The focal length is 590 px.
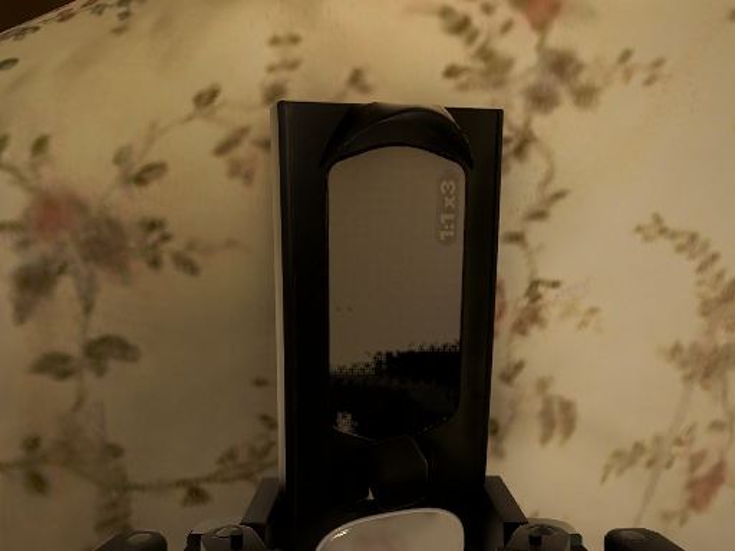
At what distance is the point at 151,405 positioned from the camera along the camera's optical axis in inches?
7.70

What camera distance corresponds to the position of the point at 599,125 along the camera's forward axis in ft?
0.682

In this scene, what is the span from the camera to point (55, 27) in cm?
21.3

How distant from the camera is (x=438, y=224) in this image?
14.9 centimetres

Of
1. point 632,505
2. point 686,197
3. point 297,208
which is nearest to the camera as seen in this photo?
point 297,208

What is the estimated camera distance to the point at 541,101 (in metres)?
0.202

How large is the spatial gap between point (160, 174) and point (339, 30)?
7.4 centimetres

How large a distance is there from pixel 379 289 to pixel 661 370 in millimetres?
151

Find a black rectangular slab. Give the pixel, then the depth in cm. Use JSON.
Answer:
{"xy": [376, 174], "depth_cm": 14.3}

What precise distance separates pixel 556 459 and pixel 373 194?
0.491 ft

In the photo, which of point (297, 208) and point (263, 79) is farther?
point (263, 79)

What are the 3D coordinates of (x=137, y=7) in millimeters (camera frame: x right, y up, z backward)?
(-82, 96, -210)

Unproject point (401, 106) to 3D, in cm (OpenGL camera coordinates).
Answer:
(0.7, 3.7, -12.9)

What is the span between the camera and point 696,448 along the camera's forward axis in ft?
0.813

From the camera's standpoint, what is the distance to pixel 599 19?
20.1cm

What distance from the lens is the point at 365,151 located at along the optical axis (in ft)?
0.462

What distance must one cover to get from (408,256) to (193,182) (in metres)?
0.082

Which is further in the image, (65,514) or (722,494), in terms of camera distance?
(722,494)
